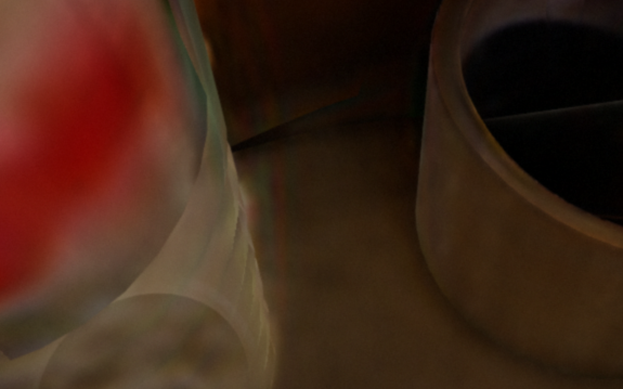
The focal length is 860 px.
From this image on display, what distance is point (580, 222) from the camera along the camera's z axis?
0.14 metres

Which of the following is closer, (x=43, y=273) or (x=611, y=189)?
(x=43, y=273)

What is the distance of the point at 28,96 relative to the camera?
0.07 m

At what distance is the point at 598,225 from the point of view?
142 millimetres

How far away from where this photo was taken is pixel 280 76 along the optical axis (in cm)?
18.9

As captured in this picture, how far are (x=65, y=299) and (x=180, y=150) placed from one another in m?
0.02

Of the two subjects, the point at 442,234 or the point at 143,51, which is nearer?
the point at 143,51

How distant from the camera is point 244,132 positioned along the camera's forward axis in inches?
8.06

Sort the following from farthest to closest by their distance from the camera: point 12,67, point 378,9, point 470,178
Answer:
point 378,9 → point 470,178 → point 12,67

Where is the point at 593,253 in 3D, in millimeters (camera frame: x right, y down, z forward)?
(48, 10, 143)

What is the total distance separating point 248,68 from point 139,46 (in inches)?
4.13

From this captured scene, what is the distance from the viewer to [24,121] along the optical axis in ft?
0.22

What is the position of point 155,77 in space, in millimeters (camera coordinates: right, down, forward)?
(-14, -10, 80)

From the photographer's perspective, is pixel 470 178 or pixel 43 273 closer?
pixel 43 273

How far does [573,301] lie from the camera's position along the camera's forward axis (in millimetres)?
160

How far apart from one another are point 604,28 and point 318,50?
0.07 meters

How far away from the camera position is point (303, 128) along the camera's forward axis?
0.738 ft

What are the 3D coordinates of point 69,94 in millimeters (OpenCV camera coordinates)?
(-19, -8, 69)

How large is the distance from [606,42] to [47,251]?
0.17m

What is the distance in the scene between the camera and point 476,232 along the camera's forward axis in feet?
0.55

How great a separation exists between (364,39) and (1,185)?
0.429 feet

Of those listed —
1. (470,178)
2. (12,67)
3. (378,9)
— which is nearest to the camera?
(12,67)
